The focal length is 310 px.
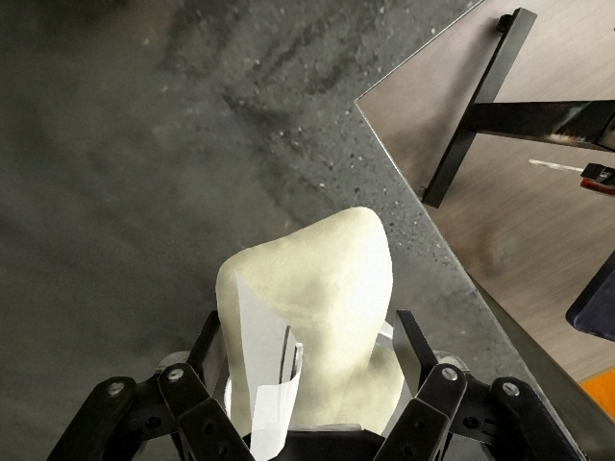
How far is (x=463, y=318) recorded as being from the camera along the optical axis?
308mm

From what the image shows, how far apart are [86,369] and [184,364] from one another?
0.303 meters

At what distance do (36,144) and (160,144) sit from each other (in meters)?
0.098

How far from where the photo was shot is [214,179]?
0.255 metres

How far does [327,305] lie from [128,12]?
238 millimetres

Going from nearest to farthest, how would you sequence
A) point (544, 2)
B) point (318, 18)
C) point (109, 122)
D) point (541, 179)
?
1. point (318, 18)
2. point (109, 122)
3. point (544, 2)
4. point (541, 179)

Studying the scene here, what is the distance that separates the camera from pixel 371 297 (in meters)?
0.127

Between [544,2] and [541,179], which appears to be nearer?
[544,2]

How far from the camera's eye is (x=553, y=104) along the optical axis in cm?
64.8

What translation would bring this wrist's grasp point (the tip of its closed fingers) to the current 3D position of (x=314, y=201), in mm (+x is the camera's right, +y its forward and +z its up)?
(4, 93, 68)

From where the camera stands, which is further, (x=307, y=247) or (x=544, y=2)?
(x=544, y=2)

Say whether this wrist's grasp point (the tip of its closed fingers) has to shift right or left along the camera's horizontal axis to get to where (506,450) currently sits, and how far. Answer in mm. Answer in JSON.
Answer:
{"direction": "right", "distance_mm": 67}

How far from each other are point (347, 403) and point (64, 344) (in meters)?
0.325

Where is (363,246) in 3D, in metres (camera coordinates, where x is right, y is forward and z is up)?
(0.023, 0.127, -0.006)

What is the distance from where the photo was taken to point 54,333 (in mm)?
312

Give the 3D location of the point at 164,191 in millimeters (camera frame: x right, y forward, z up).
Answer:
(-119, 258, 32)

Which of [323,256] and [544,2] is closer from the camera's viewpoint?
[323,256]

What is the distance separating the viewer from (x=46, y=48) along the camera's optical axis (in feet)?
0.718

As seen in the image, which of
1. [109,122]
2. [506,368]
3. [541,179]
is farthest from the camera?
[541,179]

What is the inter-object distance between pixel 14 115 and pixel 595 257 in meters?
1.732

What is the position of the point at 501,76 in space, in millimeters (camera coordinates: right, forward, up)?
(574, 920, 457)

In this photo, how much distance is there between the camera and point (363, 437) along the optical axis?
0.303 feet

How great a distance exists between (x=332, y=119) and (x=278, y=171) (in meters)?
0.059

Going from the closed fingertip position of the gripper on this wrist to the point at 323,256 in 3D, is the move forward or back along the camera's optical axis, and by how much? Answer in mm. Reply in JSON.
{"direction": "back", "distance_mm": 43}

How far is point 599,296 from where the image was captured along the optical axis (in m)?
0.390

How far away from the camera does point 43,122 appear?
9.34 inches

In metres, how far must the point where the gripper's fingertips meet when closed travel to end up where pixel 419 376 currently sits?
0.065
